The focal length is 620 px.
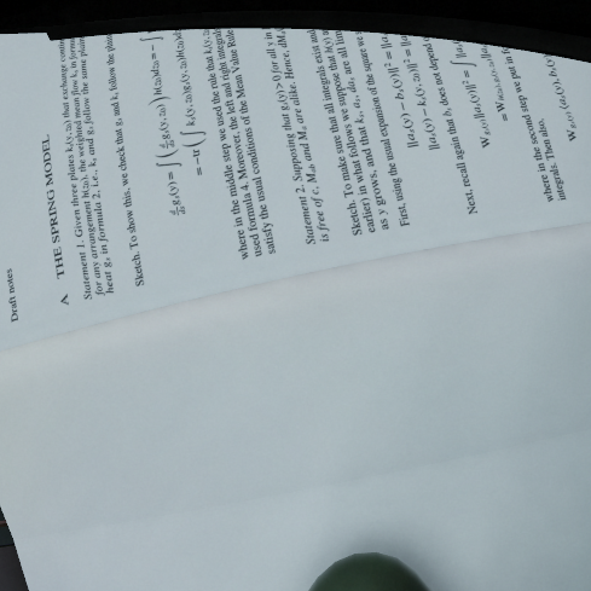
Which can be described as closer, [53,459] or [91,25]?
[91,25]

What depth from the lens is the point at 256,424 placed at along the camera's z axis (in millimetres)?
165

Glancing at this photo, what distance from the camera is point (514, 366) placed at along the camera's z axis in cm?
16.0

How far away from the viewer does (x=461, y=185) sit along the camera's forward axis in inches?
6.53

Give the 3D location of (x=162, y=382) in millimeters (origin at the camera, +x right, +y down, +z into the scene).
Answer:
(-36, 23, 166)

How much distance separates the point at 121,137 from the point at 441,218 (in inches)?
3.76

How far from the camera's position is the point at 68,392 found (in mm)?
168

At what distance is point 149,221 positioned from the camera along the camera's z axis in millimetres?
174

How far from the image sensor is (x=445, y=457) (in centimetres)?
16.3

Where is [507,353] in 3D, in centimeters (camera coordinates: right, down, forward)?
(5.7, 1.5, 16.0)

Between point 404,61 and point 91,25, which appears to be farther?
point 404,61

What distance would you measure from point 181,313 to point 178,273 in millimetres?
12

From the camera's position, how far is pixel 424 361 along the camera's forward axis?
161mm

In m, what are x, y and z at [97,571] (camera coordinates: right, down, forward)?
(-0.062, 0.082, 0.170)

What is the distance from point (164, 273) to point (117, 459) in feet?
0.179

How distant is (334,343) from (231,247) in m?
0.039

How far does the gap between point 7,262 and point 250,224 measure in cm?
7.6

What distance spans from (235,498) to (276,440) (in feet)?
0.070

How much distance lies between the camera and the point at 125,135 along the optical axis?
0.584 feet

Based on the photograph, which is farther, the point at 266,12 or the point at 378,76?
the point at 378,76

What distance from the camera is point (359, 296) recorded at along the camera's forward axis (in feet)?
0.528
